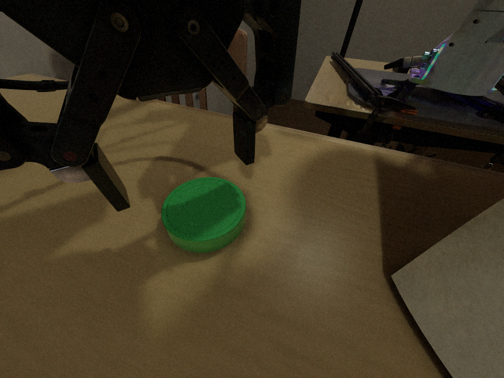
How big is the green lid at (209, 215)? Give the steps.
Actual size ≈ 6.7 cm
Opposite edges: (161, 215), (245, 215)
Size in pixels = 245 − 161 = 84 px
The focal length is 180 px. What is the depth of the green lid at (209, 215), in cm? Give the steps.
Depth = focal length × actual size / size in pixels = 180 × 6.7 / 84 = 14.4 cm
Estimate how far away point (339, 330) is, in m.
0.114
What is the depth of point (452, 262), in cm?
10.2
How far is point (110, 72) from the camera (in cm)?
6.8
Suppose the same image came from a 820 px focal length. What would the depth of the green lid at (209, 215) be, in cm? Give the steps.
Depth = focal length × actual size / size in pixels = 820 × 6.7 / 84 = 65.4 cm
